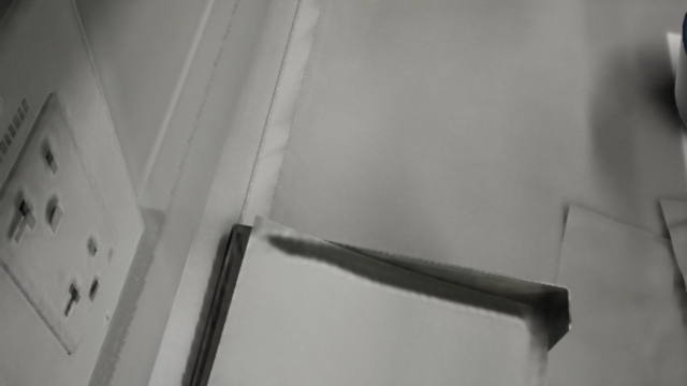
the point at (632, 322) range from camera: 0.446 m
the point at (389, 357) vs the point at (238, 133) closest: the point at (389, 357)
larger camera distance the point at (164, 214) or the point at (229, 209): the point at (229, 209)
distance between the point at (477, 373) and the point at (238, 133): 0.175 m
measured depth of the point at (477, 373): 0.325 m
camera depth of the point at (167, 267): 0.289 m
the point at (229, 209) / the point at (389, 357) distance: 0.108 m
